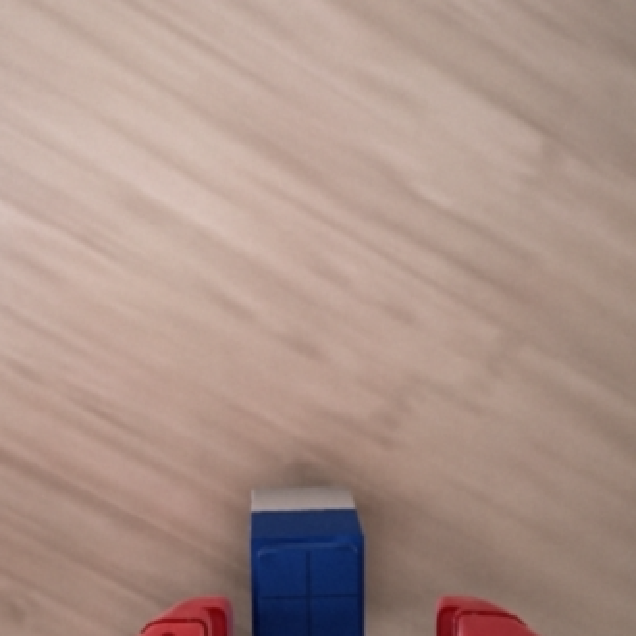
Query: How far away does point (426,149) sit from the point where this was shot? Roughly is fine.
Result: 4 inches
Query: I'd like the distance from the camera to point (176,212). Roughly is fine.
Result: 4 inches
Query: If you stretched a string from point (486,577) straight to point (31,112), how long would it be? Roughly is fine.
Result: 4 inches
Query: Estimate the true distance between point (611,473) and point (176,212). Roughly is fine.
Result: 3 inches
